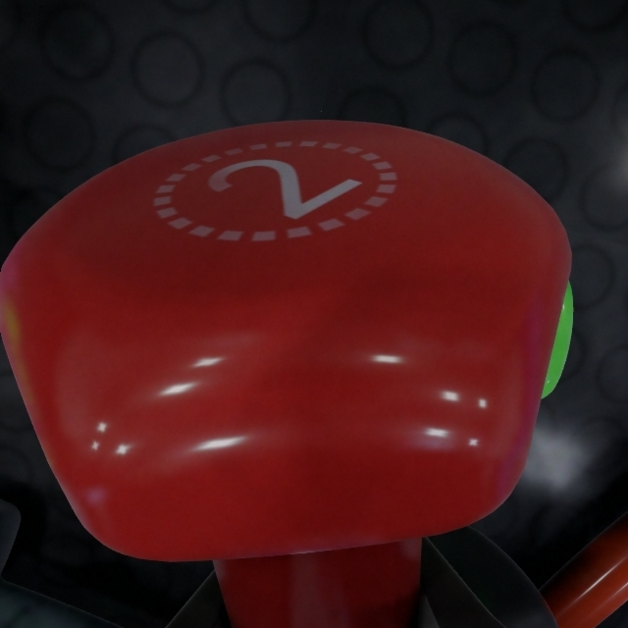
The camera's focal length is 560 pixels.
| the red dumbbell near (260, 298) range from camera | 3.5 centimeters |
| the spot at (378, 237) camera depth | 4.0 centimeters |
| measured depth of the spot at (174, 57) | 21.1 centimeters |
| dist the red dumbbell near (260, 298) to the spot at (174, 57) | 20.6 centimeters |
